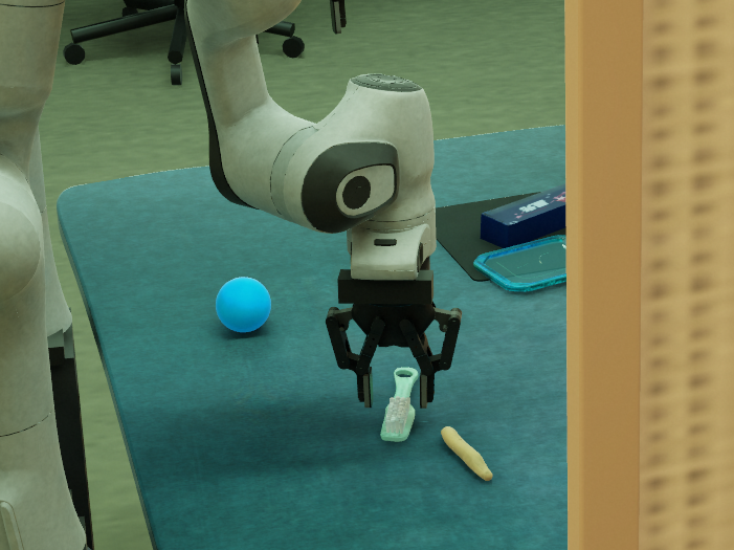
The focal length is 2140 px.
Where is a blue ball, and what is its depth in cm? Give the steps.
Location: (242, 293)
Edge pixels: (215, 304), (271, 304)
Span in the image = 271 - 215 = 56 px
Physical span: about 6.2 cm
Depth = focal length * physical span / span in the image = 2140 * 6.2 / 56 = 236.9 cm
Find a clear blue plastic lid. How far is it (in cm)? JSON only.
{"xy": [531, 276], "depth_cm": 253.2}
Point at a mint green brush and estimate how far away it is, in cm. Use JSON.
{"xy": [398, 410], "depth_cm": 218.4}
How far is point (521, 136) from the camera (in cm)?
300.7
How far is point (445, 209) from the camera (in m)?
2.75
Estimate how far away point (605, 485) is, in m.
0.97
